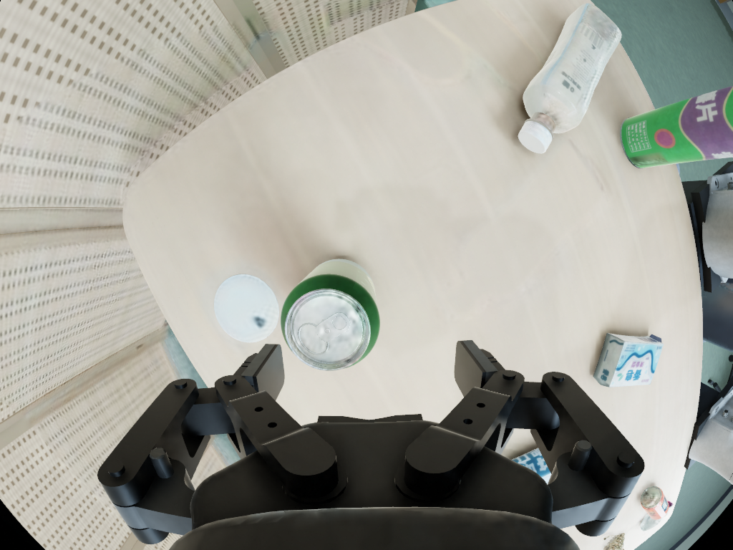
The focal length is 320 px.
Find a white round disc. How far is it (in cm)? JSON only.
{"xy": [248, 320], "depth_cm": 29.9}
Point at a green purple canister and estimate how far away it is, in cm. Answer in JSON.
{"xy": [678, 139], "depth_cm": 18.6}
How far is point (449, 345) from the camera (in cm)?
30.9
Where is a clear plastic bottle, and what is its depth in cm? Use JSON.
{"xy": [583, 40], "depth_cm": 20.4}
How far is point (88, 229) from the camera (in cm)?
37.9
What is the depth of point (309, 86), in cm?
26.7
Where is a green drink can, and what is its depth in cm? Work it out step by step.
Pixel: (338, 335)
Endpoints: (301, 281), (368, 354)
Size in the image = sqrt((368 - 301)^2 + (354 - 281)^2) = 99 px
Physical size ≈ 6.3 cm
Depth = focal length * physical size / size in the image = 320 * 6.3 / 99 = 20.4 cm
